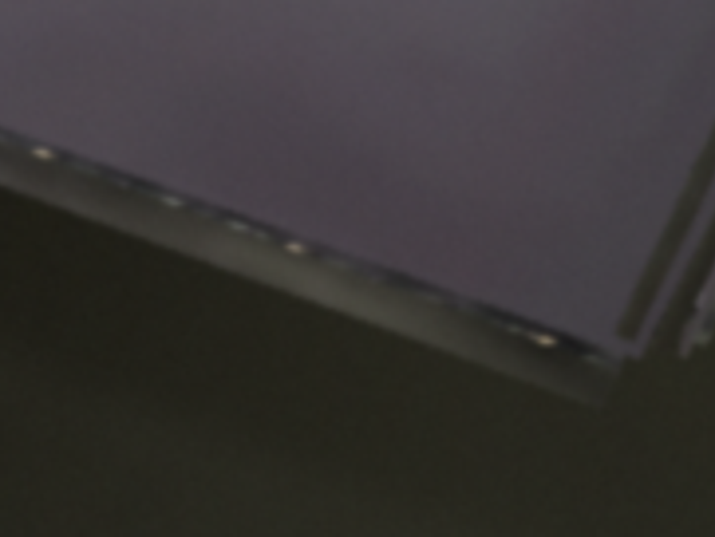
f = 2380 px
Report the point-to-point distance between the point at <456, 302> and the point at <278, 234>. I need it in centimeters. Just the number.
9.4
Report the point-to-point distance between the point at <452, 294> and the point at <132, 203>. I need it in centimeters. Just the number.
16.5
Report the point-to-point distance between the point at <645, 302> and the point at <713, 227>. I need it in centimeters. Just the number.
6.0
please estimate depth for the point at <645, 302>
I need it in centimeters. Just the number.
115.6
